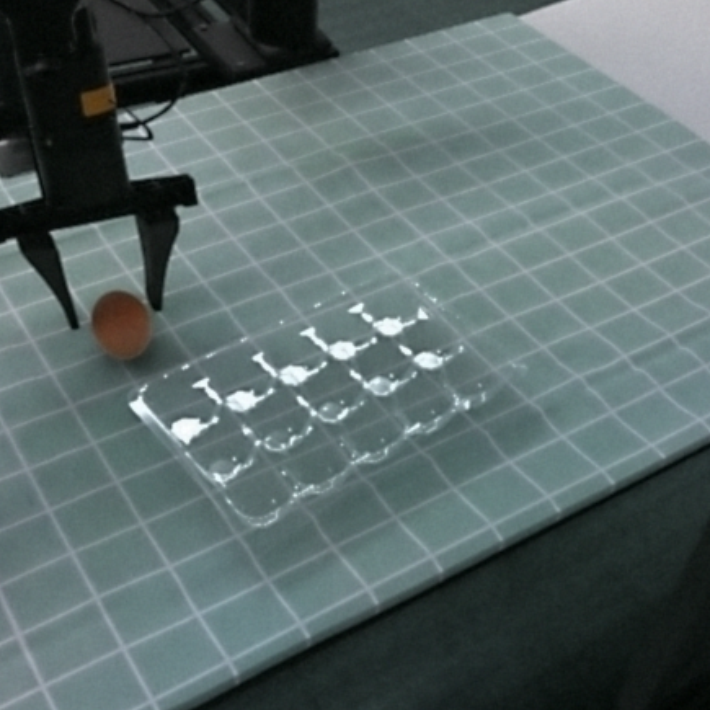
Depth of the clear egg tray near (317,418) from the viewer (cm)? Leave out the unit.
65.7
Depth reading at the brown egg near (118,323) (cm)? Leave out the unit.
70.1
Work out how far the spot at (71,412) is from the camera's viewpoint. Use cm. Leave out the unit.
69.0
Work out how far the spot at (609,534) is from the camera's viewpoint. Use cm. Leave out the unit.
157.4
